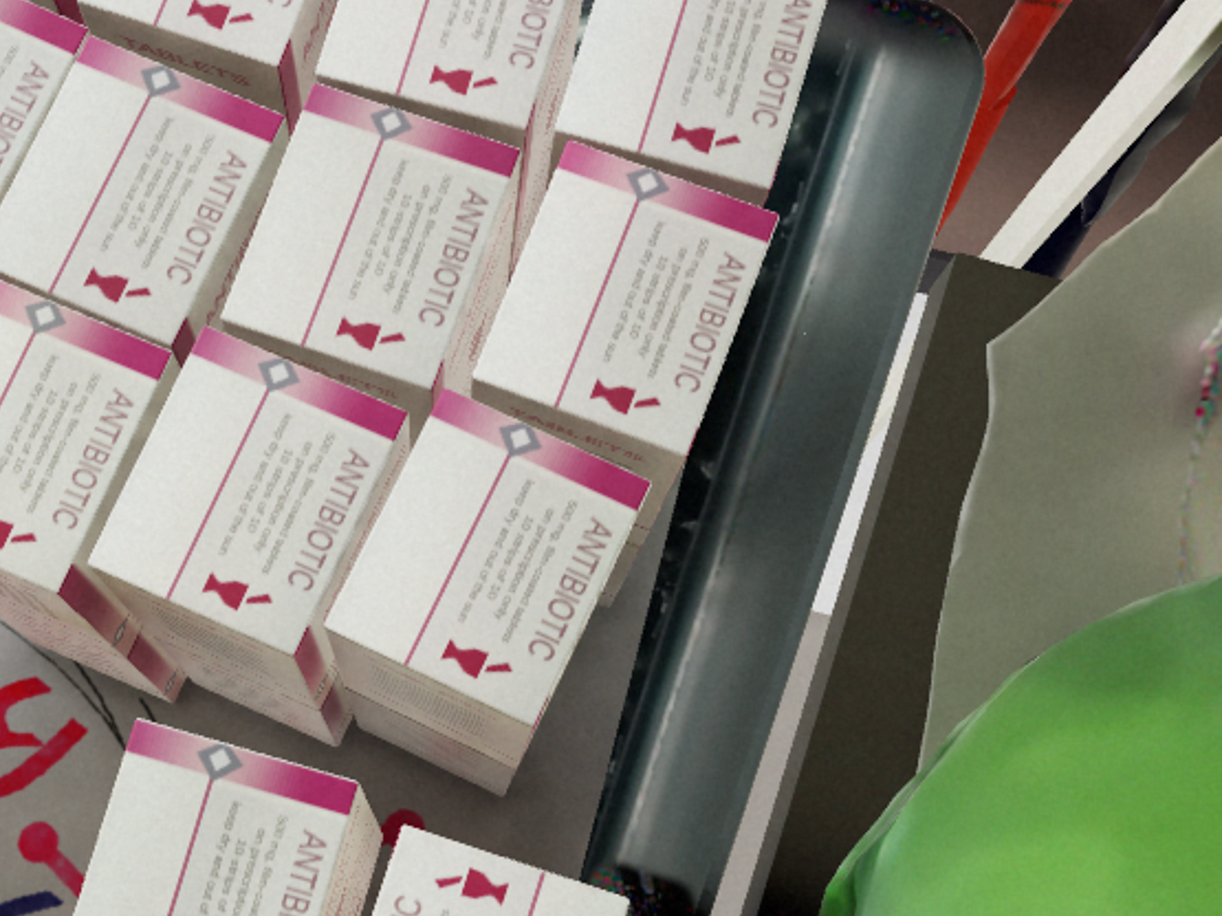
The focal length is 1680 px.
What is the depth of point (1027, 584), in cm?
52.6
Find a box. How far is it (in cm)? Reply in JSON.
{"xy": [507, 505], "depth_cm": 41.6}
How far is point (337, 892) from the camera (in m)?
0.439
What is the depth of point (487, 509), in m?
0.416
